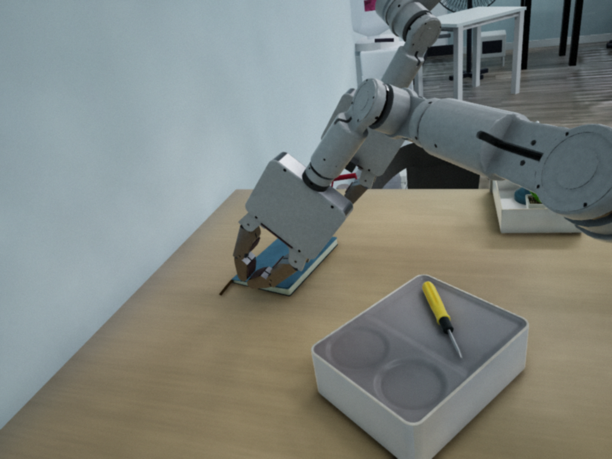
<question>Looking at this photo, what's the depth of the yellow handled screwdriver at pixel (431, 293) in cm?</question>
<answer>About 78.0 centimeters.</answer>
<question>Depth order question: does the point at (382, 376) come after the point at (154, 384) going away from the camera?</question>
<answer>No.</answer>
<question>Checking: how far is the yellow handled screwdriver at pixel (431, 293) from the point at (154, 384) in cm?</question>
<answer>About 48.3 centimeters.</answer>
<question>Could you estimate how far the point at (404, 404) is from the camera in cm?</question>
<answer>About 62.1 centimeters.</answer>
<question>Seen from the camera, which is farther off, the point at (236, 201) or the point at (339, 299)?</question>
<answer>The point at (236, 201).</answer>
<question>How far into the scene is the point at (277, 351), counting from the camera in cm?</question>
<answer>About 85.7 centimeters.</answer>
<question>Estimate depth: the point at (41, 454). [cm]</question>
<answer>About 73.3 centimeters.</answer>
